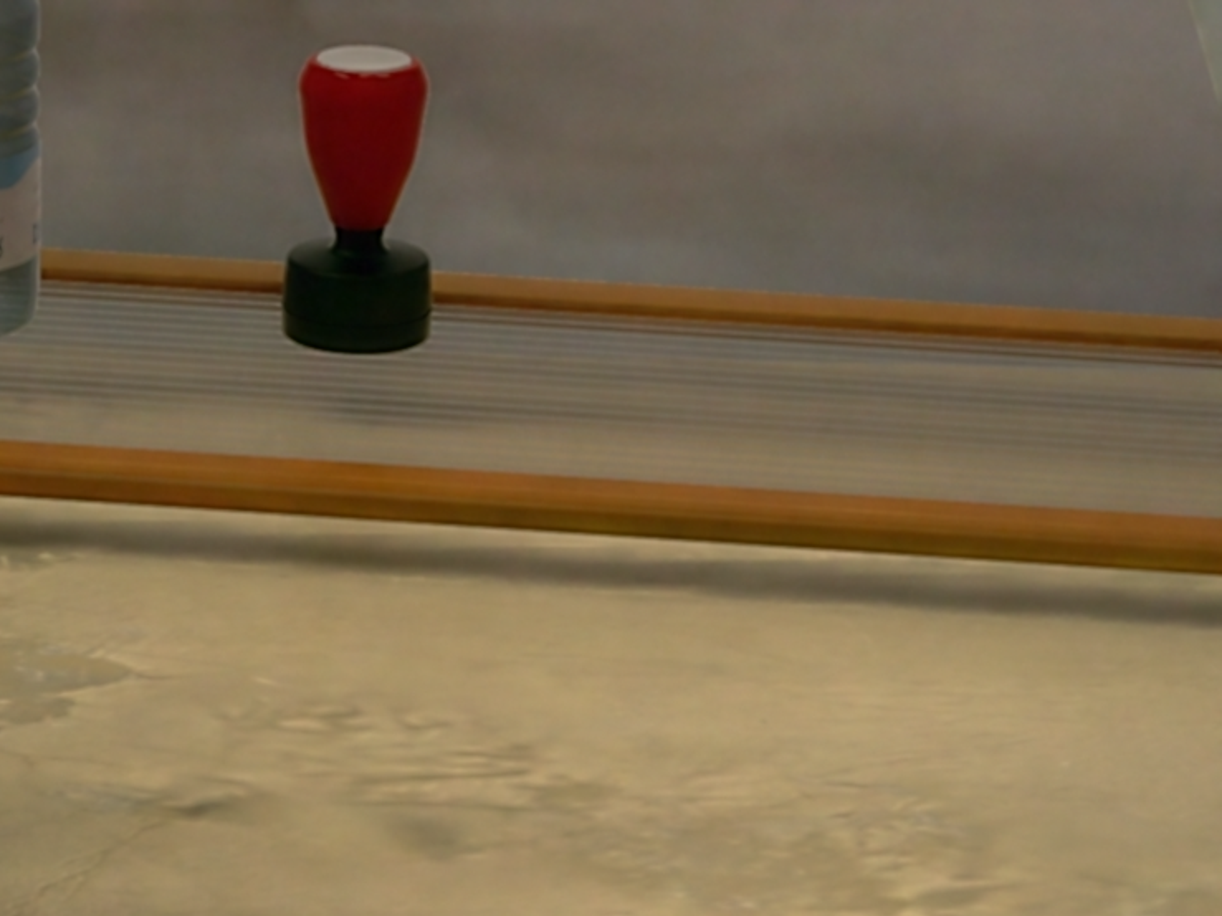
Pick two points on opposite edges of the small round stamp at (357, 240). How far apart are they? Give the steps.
Real size ≈ 8.1 cm
Edge pixels: (357, 46), (357, 355)
Size in pixels = 355 - 46 = 309 px
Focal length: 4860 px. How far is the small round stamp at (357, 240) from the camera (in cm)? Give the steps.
Depth = focal length * real size / size in pixels = 4860 * 8.1 / 309 = 127.4 cm
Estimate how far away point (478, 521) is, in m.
1.18
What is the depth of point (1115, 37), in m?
1.39
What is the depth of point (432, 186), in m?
1.40
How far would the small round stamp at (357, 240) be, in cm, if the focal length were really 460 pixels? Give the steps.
Depth = focal length * real size / size in pixels = 460 * 8.1 / 309 = 12.1 cm
